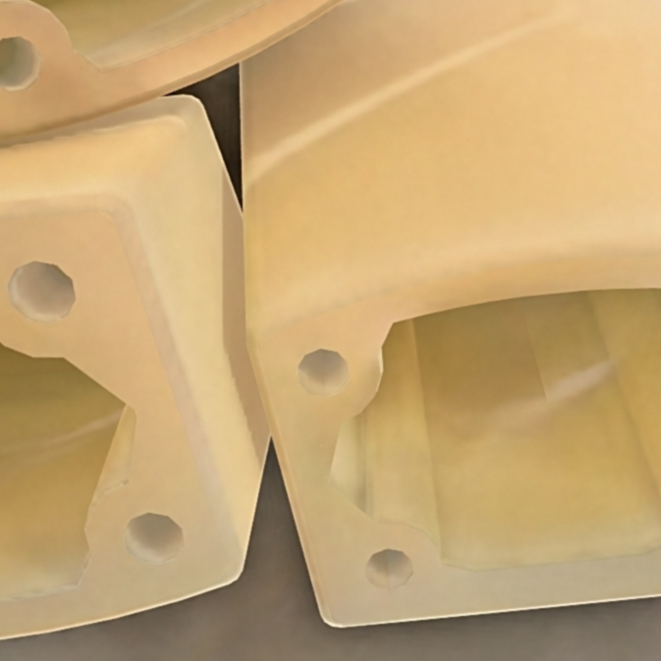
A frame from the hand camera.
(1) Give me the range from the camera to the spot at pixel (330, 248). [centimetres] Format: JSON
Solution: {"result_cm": 7.5}
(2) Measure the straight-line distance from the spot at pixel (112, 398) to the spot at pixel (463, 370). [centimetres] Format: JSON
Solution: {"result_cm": 2.6}
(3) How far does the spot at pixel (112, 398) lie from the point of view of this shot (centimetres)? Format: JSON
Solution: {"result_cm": 9.1}
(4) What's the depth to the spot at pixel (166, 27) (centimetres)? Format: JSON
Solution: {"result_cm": 7.8}
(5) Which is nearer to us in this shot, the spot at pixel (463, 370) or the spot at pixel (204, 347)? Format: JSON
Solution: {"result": "spot at pixel (204, 347)"}
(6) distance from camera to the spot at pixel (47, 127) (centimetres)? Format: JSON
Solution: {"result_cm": 7.3}
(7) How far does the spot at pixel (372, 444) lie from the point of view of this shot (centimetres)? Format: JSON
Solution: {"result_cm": 8.4}
